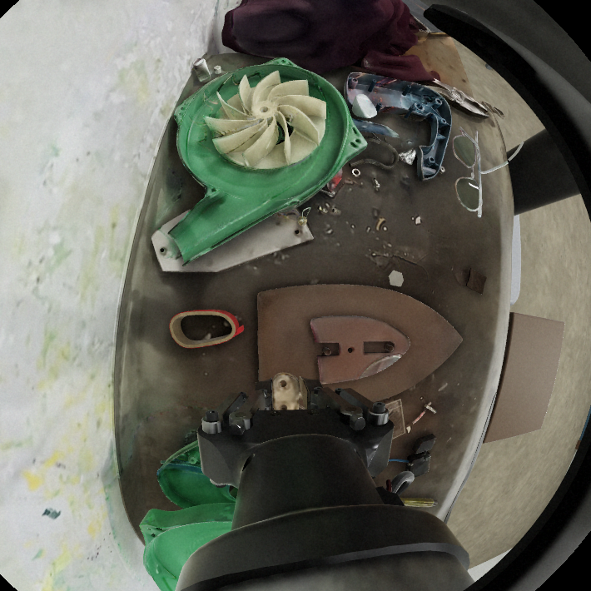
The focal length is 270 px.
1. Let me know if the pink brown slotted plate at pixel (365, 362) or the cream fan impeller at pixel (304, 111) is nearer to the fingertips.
pink brown slotted plate
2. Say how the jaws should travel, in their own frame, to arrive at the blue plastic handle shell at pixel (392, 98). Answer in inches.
right: 6.2, then up: 14.0, then forward: 2.3
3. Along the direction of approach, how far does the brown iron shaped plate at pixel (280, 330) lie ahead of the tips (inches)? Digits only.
2.2
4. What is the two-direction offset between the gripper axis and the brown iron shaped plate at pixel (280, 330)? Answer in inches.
left: 0.1, then up: 1.4
